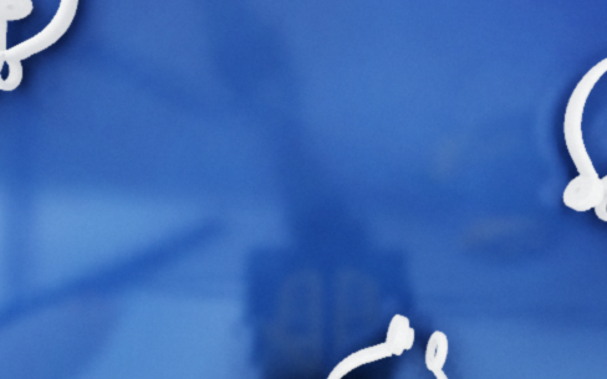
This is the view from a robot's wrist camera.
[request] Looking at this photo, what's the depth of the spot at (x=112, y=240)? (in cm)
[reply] Roughly 12.1 cm
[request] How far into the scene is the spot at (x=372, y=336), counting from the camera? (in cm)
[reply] Roughly 11.6 cm
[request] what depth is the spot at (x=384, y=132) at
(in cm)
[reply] Roughly 11.1 cm
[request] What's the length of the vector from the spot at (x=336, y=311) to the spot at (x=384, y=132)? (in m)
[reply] Roughly 0.064 m
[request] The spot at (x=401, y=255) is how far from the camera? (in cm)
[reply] Roughly 11.3 cm
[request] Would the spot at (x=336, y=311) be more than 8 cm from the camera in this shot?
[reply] Yep
